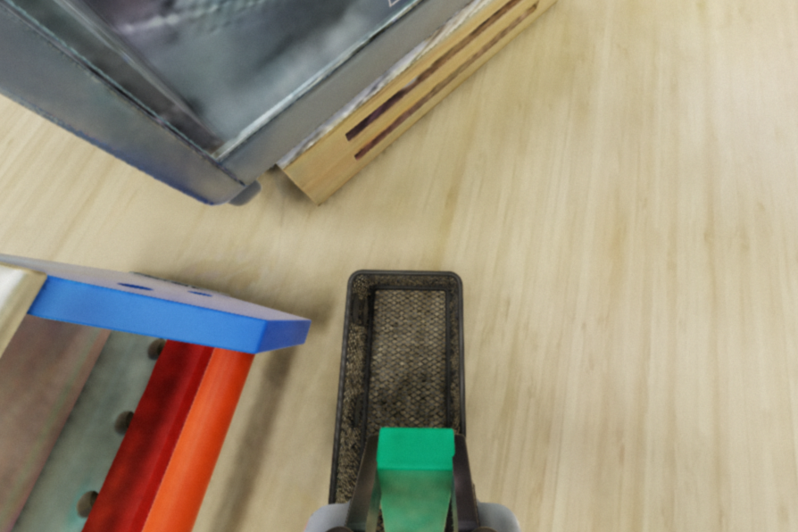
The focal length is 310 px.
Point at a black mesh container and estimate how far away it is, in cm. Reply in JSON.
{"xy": [455, 337], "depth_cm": 17.2}
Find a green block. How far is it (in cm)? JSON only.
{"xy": [406, 482], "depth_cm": 11.7}
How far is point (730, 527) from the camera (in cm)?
18.0
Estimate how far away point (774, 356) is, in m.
0.208
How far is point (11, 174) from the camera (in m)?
0.239
